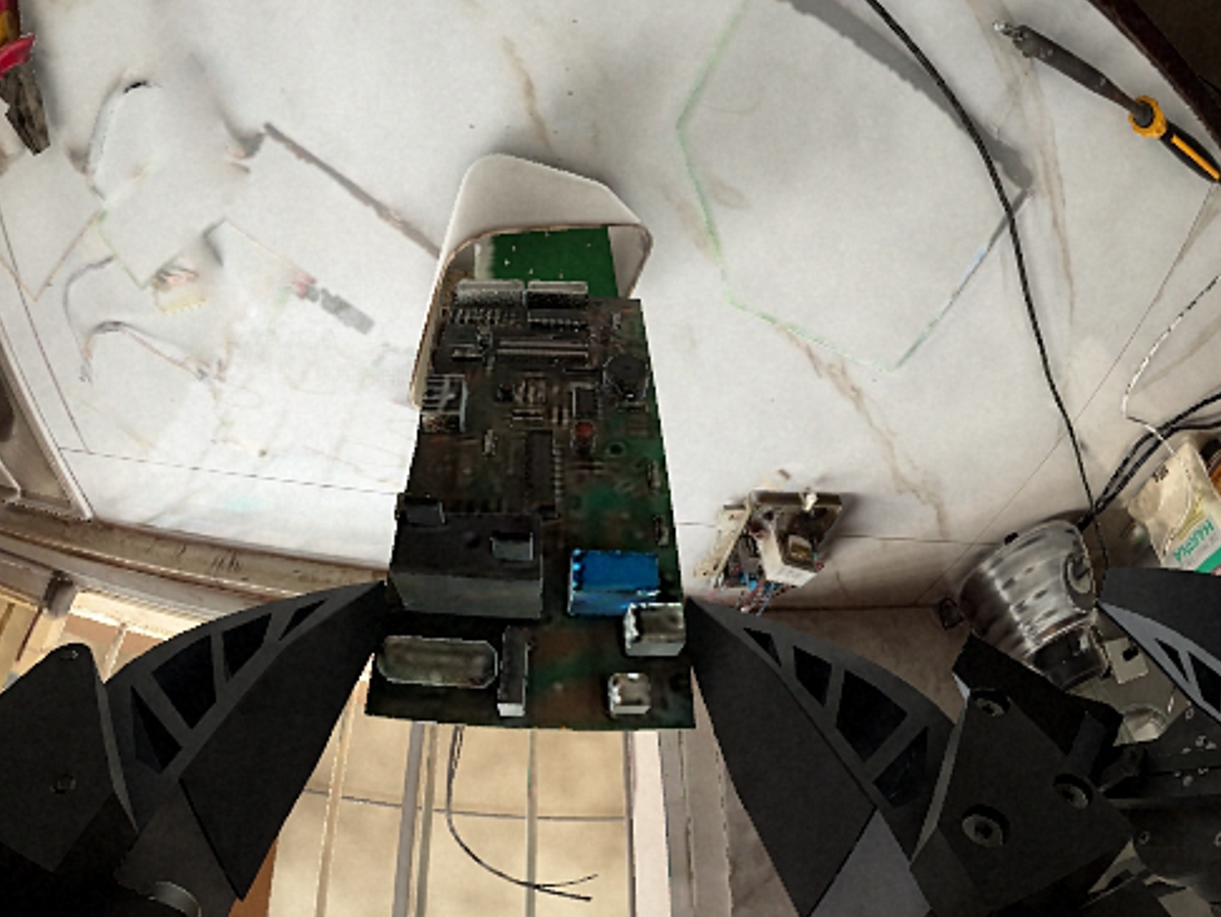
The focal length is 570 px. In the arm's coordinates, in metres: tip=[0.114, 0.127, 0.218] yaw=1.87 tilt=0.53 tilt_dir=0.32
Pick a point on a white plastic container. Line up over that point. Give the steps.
White plastic container: at (491, 184)
Where the gripper would land: (545, 268)
Error right in the picture ≈ -0.025 m
Error up in the picture ≈ 0.035 m
Picture right, in the arm's axes = (cos(yaw), sin(yaw)) = (cos(1.87), sin(1.87)) = (-0.295, 0.956)
Picture up, in the arm's axes = (-sin(yaw), cos(yaw)) = (-0.956, -0.295)
Move = error right × picture right + error up × picture up = -0.025 × (-0.295, 0.956) + 0.035 × (-0.956, -0.295) = (-0.026, -0.034) m
Goal = tip + move = (0.114, 0.127) + (-0.026, -0.034) = (0.088, 0.093) m
Length of the move = √((-0.026)² + (-0.034)²) = 0.043 m
Lined up before the move (within 0.02 m)? 0.043 ≥ 0.02, so no
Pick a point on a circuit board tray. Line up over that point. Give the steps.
Circuit board tray: at (762, 526)
Where the gripper would land: (545, 268)
Error right in the picture ≈ 0.184 m
Error up in the picture ≈ -0.227 m
Picture right, in the arm's axes = (cos(yaw), sin(yaw)) = (cos(1.87), sin(1.87)) = (-0.295, 0.956)
Picture up, in the arm's axes = (-sin(yaw), cos(yaw)) = (-0.956, -0.295)
Move = error right × picture right + error up × picture up = 0.184 × (-0.295, 0.956) + (-0.227) × (-0.956, -0.295) = (0.163, 0.243) m
Goal = tip + move = (0.114, 0.127) + (0.163, 0.243) = (0.277, 0.370) m
Length of the move = √(0.163² + 0.243²) = 0.293 m
Lined up before the move (within 0.02 m)? 0.293 ≥ 0.02, so no
